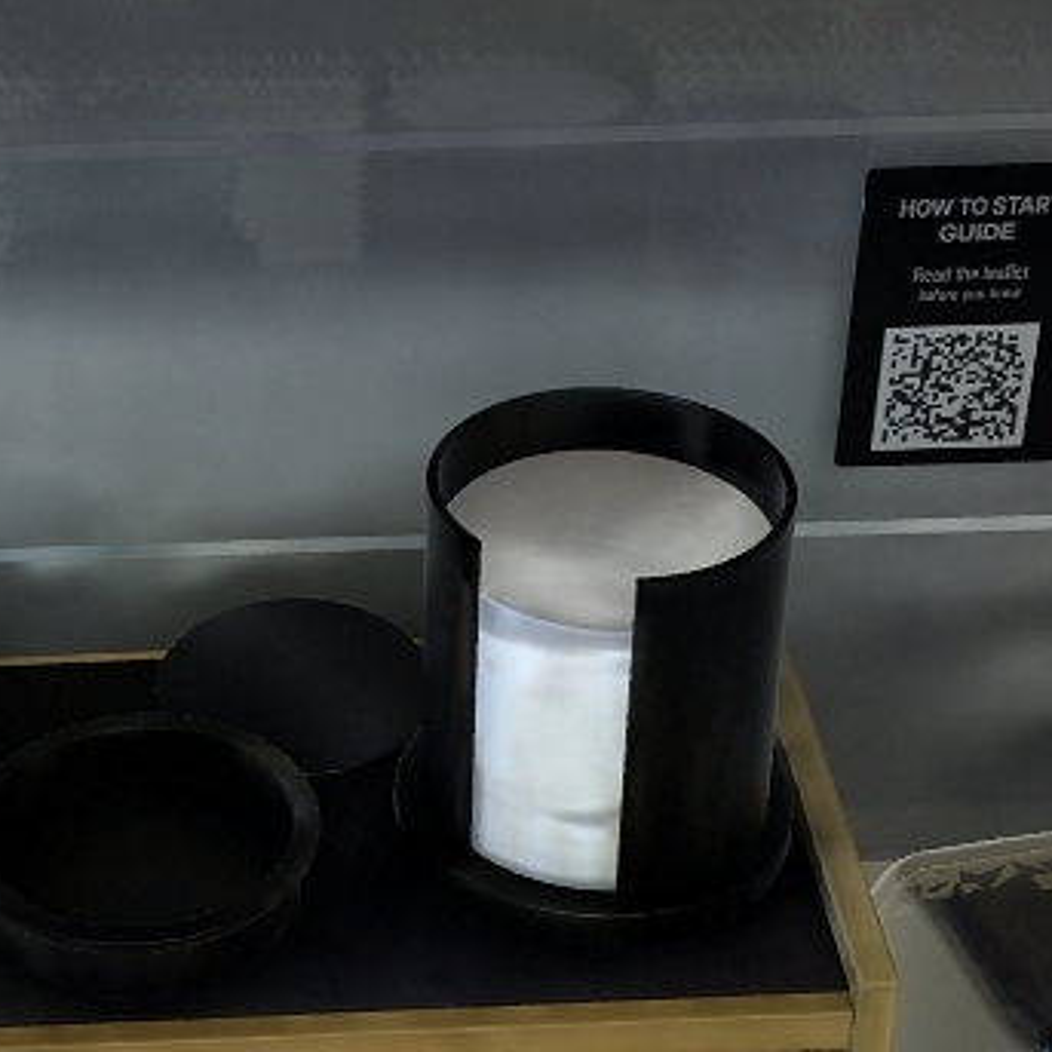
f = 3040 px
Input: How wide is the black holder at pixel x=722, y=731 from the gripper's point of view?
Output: 0.067 meters
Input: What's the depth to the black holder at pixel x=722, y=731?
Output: 0.566 meters
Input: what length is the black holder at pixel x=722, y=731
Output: 0.108 meters
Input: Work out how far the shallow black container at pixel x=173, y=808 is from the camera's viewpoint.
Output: 0.617 meters
